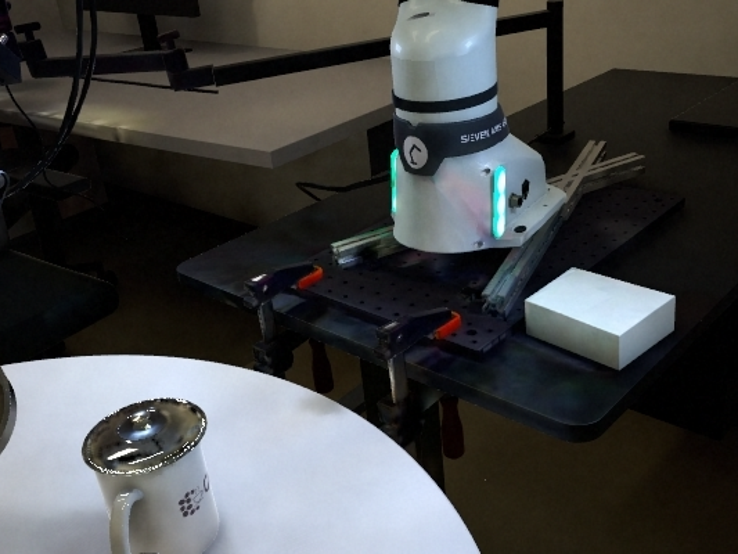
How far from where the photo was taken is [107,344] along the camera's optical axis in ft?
8.15

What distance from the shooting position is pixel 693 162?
1.22m

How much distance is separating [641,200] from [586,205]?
7.3 cm

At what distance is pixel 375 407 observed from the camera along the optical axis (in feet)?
3.27

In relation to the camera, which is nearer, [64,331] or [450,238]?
[450,238]

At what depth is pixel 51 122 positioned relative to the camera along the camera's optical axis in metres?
1.99

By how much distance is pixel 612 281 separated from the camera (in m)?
0.82

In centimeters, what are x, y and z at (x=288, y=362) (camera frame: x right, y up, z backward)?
(-9.3, -9.9, -95.3)

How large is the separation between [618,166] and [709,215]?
14.7cm

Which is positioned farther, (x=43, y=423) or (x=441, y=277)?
(x=441, y=277)

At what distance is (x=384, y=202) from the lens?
1.20 m

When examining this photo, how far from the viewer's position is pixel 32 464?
2.579 feet

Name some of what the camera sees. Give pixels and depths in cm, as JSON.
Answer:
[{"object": "white box", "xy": [608, 333], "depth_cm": 73.9}, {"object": "lid", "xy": [169, 420], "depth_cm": 63.9}]

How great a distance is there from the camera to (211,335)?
2.47m

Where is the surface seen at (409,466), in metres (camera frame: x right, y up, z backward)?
(0.036, -0.167, -0.727)

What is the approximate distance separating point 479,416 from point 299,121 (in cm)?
82.2

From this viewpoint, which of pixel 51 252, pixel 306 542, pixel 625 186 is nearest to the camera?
pixel 306 542

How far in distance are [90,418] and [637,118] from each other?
105.8 cm
